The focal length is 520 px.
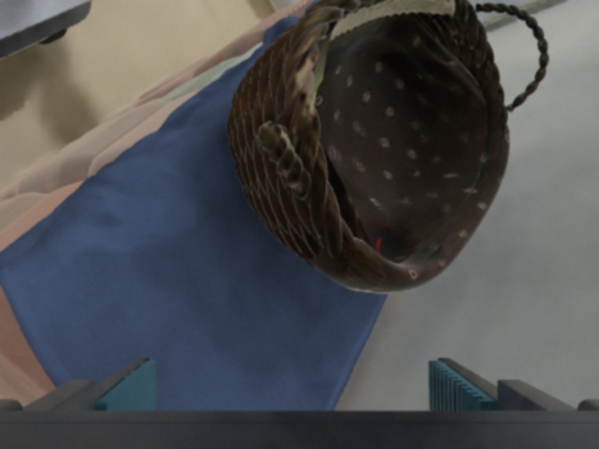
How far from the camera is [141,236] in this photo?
1.047 feet

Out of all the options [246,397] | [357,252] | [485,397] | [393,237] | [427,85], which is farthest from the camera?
[427,85]

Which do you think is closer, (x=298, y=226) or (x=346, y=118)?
(x=298, y=226)

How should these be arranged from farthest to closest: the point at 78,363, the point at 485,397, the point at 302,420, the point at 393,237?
the point at 393,237 > the point at 78,363 > the point at 485,397 > the point at 302,420

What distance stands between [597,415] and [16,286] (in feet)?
0.919

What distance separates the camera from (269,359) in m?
0.372

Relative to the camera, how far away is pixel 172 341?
31.7 cm

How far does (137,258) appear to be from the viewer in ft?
1.018

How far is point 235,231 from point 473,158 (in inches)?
10.03

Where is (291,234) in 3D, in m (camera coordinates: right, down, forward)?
(-0.005, 0.006, 0.328)

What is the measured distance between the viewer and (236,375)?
34.6 centimetres

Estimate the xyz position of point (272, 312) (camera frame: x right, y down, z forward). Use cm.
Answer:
(-2.0, 6.5, 38.3)

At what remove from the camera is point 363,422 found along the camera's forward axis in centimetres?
7.2

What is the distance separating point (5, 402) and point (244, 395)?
10.70 inches

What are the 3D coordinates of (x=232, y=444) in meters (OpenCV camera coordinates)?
(-0.008, 0.027, 0.064)

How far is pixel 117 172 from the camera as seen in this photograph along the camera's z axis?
0.342 meters

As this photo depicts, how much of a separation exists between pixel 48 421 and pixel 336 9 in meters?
0.304

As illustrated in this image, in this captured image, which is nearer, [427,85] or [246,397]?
[246,397]

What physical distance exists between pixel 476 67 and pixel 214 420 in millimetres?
493

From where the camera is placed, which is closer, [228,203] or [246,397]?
[246,397]

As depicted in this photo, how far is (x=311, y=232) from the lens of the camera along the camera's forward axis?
0.312 metres

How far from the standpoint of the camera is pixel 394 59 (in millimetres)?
505

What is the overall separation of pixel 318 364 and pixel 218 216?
146mm
